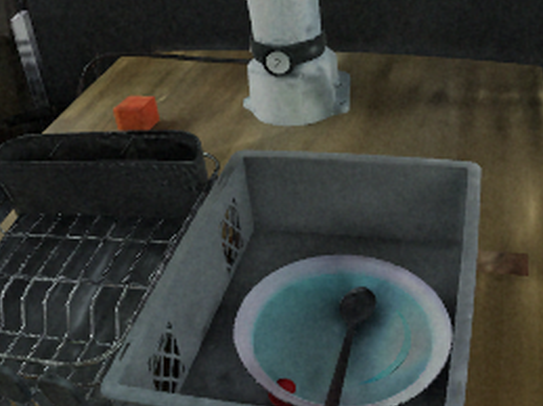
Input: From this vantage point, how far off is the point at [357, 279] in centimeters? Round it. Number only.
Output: 78
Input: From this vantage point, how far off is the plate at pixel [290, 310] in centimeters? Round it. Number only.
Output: 74
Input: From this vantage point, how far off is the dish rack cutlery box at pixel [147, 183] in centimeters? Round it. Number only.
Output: 81
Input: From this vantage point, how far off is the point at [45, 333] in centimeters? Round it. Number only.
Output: 71
